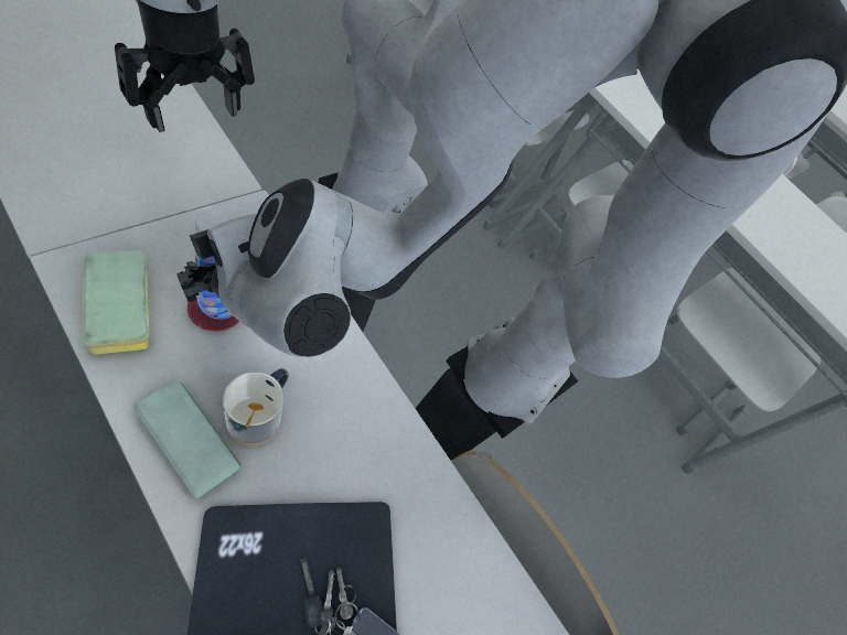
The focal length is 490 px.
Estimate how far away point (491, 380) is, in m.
0.822
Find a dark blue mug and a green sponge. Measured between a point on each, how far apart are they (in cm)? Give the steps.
Dark blue mug: pixel (252, 384), depth ≈ 71.7 cm
Green sponge: pixel (205, 464), depth ≈ 67.3 cm
Gap in the image plane ≈ 11.5 cm
Depth gap = 71.7 - 67.3 = 4.4 cm
Straight-line distance = sqrt(gap in the image plane^2 + depth gap^2) = sqrt(11.5^2 + 4.4^2) = 12.3 cm
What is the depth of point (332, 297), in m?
0.477
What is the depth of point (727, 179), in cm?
41.5
